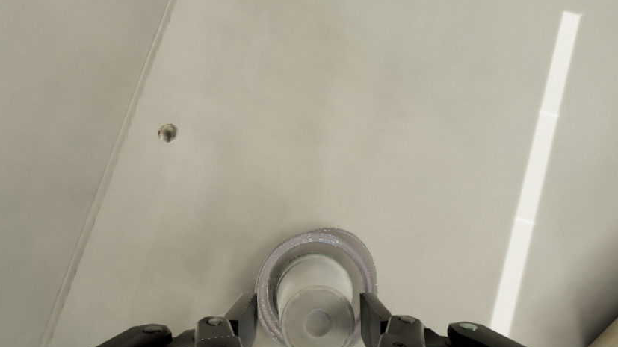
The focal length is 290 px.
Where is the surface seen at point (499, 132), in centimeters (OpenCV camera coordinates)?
(13.8, -3.0, 21.3)

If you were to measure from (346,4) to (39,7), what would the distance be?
0.18 meters

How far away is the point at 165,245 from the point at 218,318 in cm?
12.2

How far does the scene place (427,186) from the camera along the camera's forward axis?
0.21 meters

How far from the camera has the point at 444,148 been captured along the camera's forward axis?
0.696ft

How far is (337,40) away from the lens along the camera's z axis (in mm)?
222

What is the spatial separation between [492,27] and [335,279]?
0.22 meters

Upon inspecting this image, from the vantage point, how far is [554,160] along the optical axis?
8.30 inches

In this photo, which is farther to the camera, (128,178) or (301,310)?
(128,178)

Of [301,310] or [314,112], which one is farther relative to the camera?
[314,112]

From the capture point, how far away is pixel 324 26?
8.79 inches

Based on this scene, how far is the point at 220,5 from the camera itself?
0.23 meters

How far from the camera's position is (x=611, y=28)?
0.728ft

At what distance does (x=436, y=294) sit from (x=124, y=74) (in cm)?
26.3

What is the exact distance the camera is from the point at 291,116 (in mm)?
215

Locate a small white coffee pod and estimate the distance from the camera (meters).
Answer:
[301, 307], 0.144 meters

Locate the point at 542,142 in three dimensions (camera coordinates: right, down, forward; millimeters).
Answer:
(168, -23, 212)
